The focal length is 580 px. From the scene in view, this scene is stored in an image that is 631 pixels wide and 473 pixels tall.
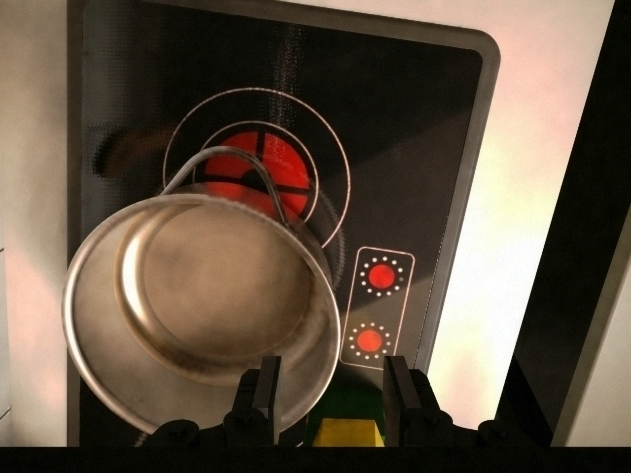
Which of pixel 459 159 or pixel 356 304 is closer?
pixel 459 159

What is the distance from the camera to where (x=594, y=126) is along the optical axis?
31.43 inches

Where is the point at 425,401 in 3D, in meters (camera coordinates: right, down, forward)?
(0.035, 0.053, 0.187)

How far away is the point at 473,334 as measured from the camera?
0.302 metres

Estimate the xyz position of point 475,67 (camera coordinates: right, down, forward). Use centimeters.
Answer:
(7.1, -7.5, 25.6)

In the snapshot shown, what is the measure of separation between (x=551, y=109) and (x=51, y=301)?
0.889 feet

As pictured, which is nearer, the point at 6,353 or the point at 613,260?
the point at 6,353

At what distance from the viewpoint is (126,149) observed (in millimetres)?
279

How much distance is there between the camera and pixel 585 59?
25.5 cm

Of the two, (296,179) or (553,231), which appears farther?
(553,231)

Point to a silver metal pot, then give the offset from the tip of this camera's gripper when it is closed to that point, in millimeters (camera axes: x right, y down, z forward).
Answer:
(257,268), offset (-36, -38, 85)

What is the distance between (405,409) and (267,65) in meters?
0.163

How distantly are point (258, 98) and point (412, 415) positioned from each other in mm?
161

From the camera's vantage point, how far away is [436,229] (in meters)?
0.281

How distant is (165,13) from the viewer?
258 millimetres

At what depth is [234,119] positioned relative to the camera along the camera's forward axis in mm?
271

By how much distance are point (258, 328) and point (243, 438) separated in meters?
0.146

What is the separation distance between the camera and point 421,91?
26.1cm
